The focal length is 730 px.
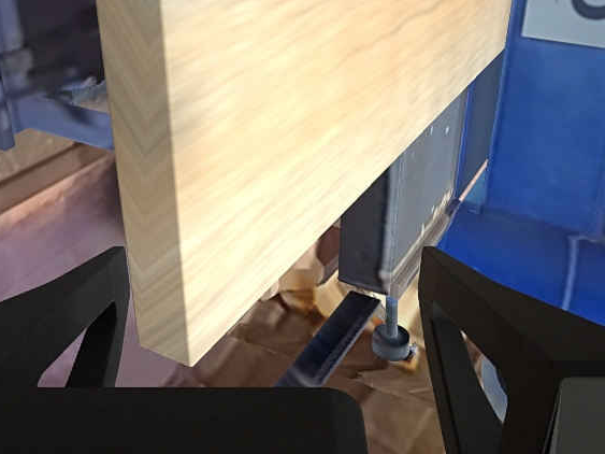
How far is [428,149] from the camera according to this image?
22.83 inches

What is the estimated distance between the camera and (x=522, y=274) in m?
0.657

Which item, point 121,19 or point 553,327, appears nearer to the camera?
point 553,327

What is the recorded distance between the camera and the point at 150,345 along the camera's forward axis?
277mm

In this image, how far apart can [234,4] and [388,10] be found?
14.0 centimetres

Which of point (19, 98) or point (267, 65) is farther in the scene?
point (19, 98)

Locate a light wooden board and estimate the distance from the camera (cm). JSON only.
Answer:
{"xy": [400, 13], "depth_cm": 36.8}

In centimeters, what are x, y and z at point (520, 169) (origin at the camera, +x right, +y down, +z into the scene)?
(19.1, -5.1, 64.4)

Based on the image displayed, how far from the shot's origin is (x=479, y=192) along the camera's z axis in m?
0.741

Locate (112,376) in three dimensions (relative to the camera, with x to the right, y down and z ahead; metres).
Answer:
(-0.043, 0.033, 0.163)

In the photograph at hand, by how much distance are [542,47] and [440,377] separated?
48.8 cm

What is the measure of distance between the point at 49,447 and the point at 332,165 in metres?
0.259

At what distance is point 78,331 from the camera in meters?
0.138

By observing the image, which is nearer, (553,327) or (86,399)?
(86,399)

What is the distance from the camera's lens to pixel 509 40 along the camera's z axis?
23.45 inches

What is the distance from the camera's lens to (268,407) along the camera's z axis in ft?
0.313

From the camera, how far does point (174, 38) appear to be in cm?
20.9

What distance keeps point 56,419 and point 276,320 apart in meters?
0.981
